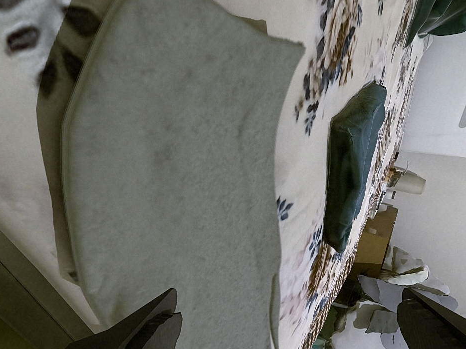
Where does pixel (33, 225) sit, left or right, with respect to the gripper?
Left
Needed: the hand-frame displacement taking the fingertips to pixel (46, 174). In inches, please.
5.3 inches left, then 1.1 inches up, then 2.9 inches forward
Gripper needs to go left or right to reach pixel (33, 254)?
Left
